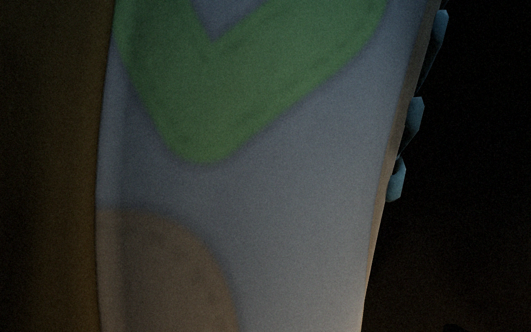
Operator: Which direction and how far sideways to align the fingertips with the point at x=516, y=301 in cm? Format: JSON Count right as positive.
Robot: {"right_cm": 11.6}
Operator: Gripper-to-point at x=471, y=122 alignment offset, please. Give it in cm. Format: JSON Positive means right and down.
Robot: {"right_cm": 9.2, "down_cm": -4.1}
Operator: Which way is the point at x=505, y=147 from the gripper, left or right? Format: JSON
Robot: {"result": "right"}
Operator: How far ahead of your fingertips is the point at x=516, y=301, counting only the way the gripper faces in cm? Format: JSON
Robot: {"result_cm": 6.2}
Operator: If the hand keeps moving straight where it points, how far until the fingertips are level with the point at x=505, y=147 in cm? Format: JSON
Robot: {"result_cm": 8.2}
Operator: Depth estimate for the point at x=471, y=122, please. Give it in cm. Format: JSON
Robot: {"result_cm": 15.5}
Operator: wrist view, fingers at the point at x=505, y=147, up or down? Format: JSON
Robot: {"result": "up"}
